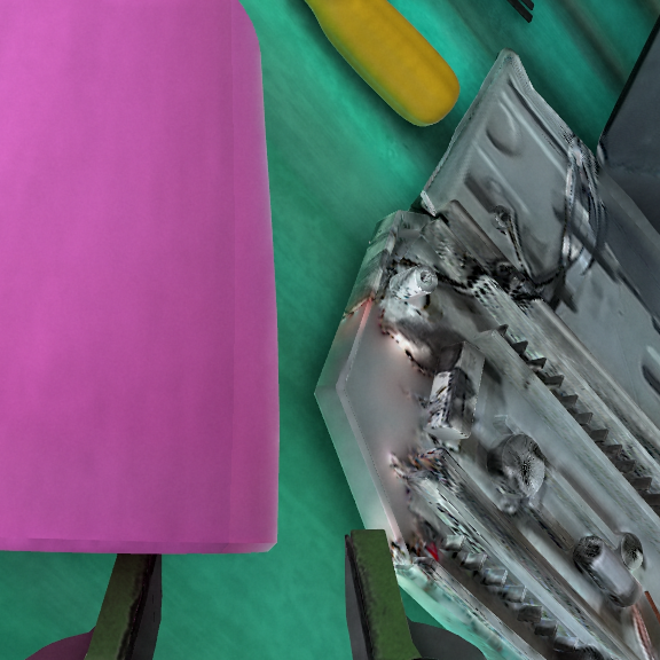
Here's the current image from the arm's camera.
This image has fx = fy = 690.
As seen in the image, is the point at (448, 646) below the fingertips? yes
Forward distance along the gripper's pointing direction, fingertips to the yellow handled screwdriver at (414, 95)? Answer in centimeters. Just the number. 18.9
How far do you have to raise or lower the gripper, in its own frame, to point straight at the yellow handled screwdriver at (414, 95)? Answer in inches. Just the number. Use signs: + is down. -4.1
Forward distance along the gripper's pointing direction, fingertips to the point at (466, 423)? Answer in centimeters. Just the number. 10.3
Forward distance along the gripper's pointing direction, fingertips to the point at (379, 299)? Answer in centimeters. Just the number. 13.0
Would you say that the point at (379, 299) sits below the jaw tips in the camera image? no
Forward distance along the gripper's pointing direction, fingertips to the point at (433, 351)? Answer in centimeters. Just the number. 12.8
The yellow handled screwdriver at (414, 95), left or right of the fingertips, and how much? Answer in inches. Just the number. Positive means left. -2.7
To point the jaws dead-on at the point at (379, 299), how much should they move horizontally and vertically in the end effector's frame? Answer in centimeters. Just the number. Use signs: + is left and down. -4.8, -2.7
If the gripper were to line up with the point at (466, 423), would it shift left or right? right
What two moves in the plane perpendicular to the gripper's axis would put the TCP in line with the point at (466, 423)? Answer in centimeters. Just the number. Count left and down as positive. -7.8, 1.4
